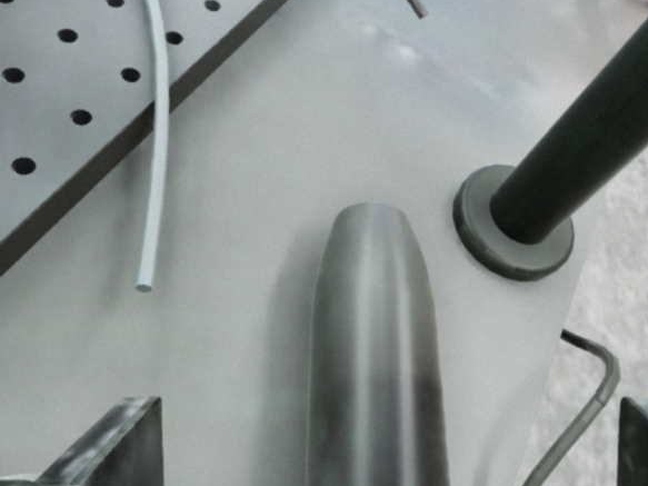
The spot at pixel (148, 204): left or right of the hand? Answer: left
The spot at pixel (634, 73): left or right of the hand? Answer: right
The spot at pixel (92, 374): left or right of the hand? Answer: left
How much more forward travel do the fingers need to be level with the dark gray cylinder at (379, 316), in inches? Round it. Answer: approximately 2 in
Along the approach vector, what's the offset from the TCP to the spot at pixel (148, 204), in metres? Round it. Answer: approximately 0.06 m
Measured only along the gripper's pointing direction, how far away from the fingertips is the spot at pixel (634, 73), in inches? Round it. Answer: approximately 2 in
